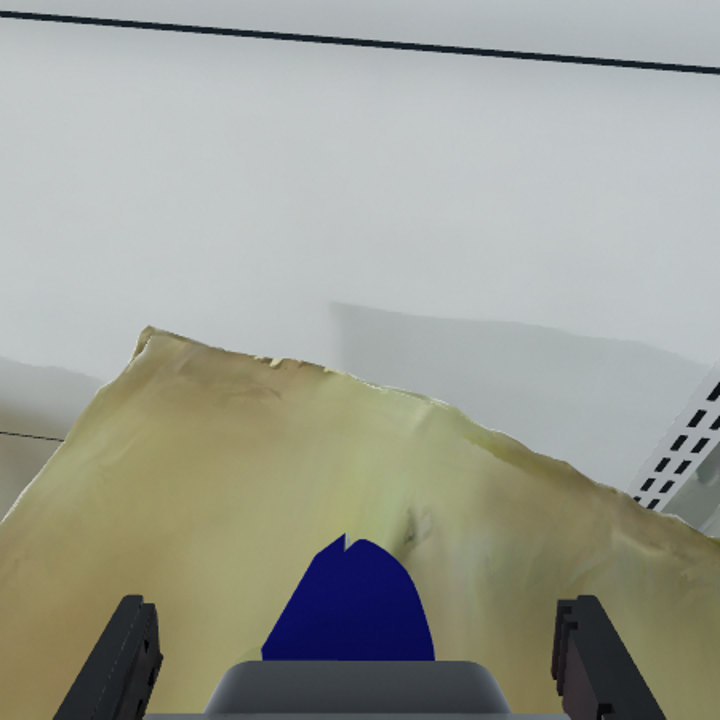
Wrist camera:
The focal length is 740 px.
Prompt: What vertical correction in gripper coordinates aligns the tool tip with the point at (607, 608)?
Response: down: 1.4 inches

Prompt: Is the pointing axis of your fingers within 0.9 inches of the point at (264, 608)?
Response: no

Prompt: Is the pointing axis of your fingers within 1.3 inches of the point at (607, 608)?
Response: no

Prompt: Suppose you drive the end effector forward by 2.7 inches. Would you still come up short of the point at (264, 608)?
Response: no

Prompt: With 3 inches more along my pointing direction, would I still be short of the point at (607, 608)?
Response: no

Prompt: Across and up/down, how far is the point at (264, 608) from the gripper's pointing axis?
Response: left: 0.9 inches / down: 1.0 inches

